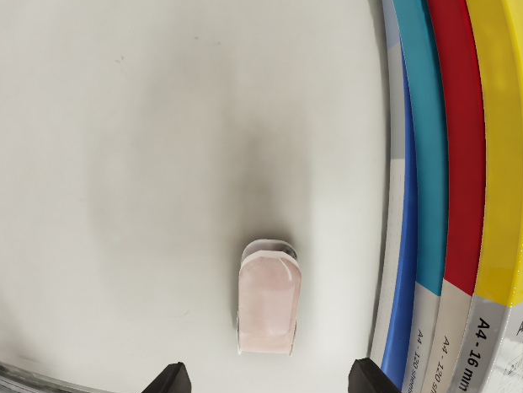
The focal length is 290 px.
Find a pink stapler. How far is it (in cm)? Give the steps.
Pixel: (266, 319)
Endpoints: (239, 295), (298, 299)
Span in pixels = √((298 - 239)² + (299 - 295)²) = 59 px
Actual span ≈ 2.3 cm
Distance from the camera = focal length × actual span / span in pixels = 290 × 2.3 / 59 = 11.3 cm
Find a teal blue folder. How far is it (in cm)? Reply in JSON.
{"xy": [432, 153], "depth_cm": 10.6}
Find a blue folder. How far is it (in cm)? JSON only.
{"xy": [402, 140], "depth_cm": 12.2}
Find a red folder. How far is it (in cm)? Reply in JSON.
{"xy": [473, 193], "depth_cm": 8.5}
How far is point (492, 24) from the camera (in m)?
0.063
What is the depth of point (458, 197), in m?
0.094
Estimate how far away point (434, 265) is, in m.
0.111
